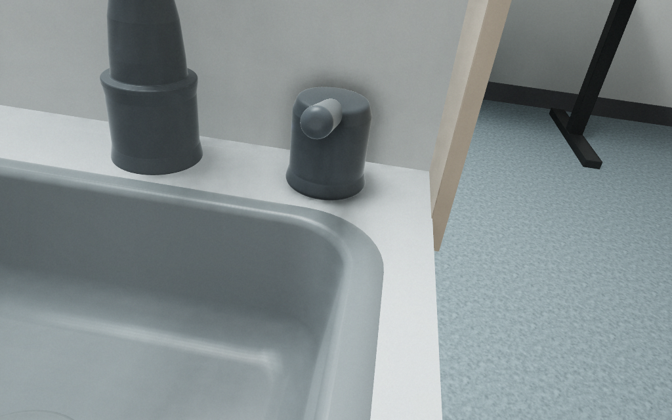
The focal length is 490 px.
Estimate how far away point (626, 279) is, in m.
1.445
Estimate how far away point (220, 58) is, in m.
0.243
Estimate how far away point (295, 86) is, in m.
0.245
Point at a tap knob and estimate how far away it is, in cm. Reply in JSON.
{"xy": [331, 128], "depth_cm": 17.2}
